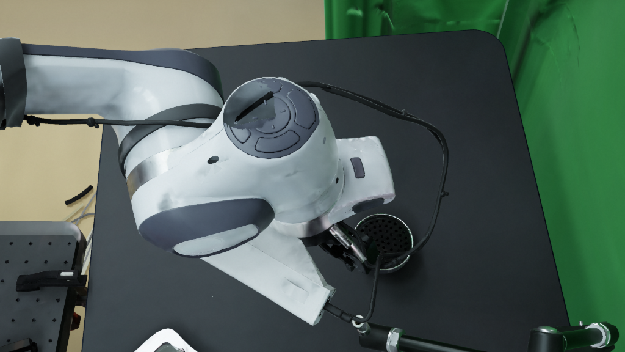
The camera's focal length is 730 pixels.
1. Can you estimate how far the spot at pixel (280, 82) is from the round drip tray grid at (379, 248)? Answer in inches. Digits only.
21.4
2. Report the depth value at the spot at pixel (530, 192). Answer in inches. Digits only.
44.5
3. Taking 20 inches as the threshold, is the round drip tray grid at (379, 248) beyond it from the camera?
Yes
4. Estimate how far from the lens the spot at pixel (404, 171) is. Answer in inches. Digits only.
45.5
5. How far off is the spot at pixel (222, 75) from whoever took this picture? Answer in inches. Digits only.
49.6
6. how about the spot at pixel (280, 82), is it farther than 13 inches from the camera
Yes
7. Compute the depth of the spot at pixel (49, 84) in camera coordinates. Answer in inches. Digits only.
21.4
